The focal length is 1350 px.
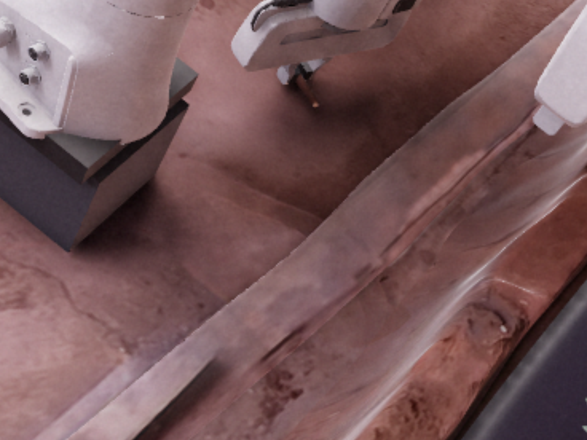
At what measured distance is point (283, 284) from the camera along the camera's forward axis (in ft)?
4.13

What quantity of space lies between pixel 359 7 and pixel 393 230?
0.23 metres

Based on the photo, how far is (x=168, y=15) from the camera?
3.453ft

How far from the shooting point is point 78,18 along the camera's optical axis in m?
1.06

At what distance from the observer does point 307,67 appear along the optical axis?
146.0 cm

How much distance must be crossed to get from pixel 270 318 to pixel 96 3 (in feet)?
1.13

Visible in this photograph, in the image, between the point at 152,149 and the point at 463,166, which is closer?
the point at 152,149

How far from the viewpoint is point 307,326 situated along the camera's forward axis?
1.25 m

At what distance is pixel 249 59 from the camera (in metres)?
1.36

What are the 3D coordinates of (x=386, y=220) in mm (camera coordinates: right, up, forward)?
(94, -1, 1366)

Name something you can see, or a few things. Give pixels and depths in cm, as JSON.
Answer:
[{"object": "long flat strip", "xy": [268, 326], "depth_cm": 122.4}]

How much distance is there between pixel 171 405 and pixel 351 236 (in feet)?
0.97

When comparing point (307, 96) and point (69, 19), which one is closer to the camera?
point (69, 19)

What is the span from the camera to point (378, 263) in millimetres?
1328

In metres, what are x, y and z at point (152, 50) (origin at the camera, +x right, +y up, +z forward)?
(-0.114, 0.137, 1.080)

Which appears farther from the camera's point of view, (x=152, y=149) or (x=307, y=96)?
(x=307, y=96)

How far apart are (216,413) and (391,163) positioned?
39.3 cm

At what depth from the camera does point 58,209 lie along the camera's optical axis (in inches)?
46.62
